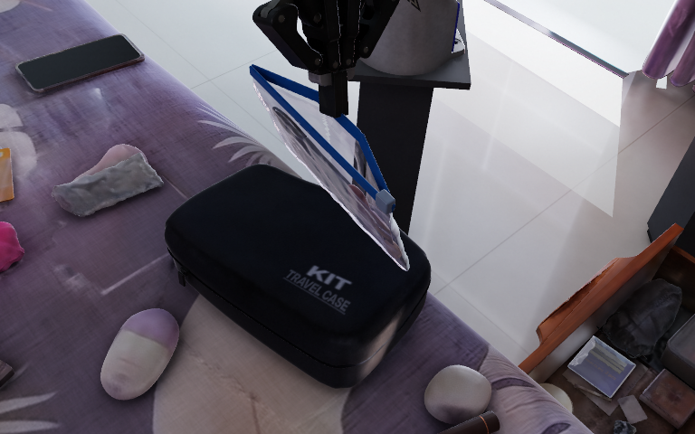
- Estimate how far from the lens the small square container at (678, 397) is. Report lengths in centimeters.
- 104.3 centimeters.
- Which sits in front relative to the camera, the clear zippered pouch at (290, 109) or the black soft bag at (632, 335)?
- The clear zippered pouch.
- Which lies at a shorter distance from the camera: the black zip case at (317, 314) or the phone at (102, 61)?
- The black zip case.
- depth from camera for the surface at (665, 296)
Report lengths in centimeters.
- 113.8 centimeters.
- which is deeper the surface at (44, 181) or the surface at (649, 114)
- The surface at (649, 114).
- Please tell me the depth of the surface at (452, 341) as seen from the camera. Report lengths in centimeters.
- 72.8 centimeters.
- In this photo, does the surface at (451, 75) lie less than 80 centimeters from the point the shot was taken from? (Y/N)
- N.
